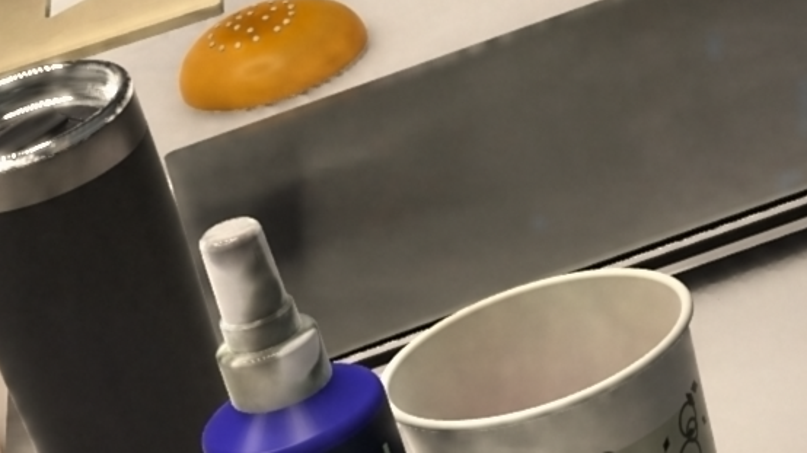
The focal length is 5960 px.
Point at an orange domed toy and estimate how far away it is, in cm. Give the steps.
Pixel: (268, 37)
Edge pixels: (179, 81), (361, 20)
Span in pixels = √((361 − 179)² + (81 − 20)²) = 192 px
Actual span ≈ 7.1 cm
Distance = focal length × actual span / span in pixels = 5960 × 7.1 / 192 = 220.4 cm
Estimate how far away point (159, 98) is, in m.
2.216
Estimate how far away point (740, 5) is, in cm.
204.3
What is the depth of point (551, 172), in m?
1.962
